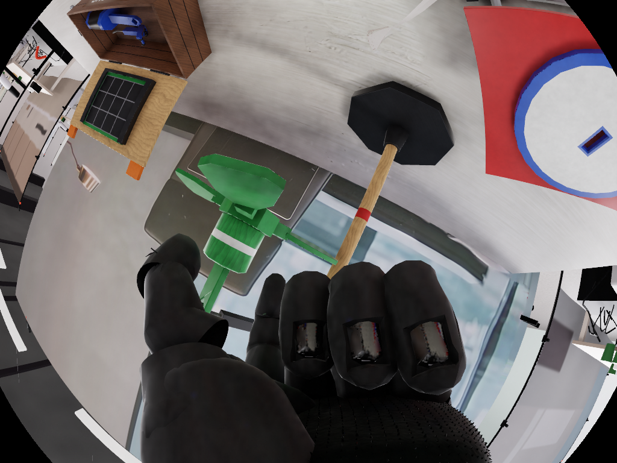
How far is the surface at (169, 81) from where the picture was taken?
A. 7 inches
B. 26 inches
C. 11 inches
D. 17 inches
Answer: C
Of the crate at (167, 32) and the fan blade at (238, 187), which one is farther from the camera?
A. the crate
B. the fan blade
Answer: A
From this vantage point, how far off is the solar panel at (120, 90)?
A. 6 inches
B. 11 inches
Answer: B
